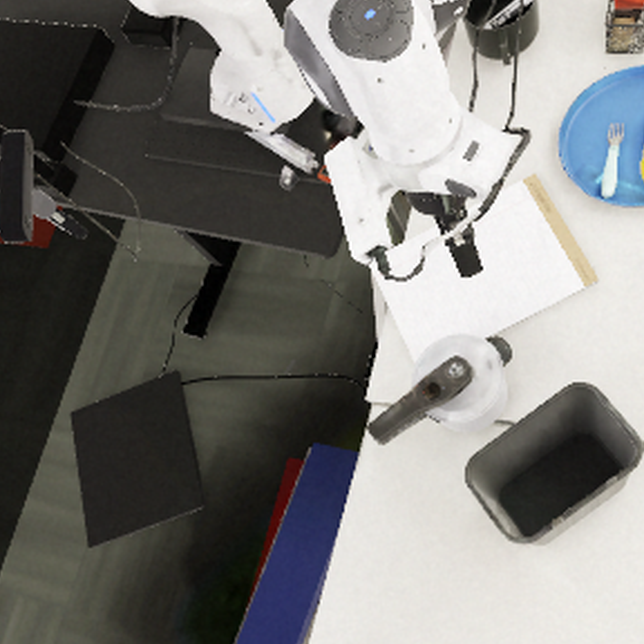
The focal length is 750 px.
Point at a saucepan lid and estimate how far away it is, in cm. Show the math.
Location: (452, 363)
Endpoints: (414, 373), (462, 422)
Span in the image = sqrt((462 - 414)^2 + (422 - 373)^2) = 69 px
Actual span ≈ 10.0 cm
Depth = focal length * actual span / span in the image = 750 * 10.0 / 69 = 108.7 cm
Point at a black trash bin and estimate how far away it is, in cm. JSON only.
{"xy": [566, 452], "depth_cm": 104.8}
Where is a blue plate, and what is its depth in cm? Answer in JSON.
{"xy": [589, 150], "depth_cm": 117.1}
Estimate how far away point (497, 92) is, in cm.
125.2
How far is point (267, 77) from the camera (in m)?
1.34
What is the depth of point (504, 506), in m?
1.05
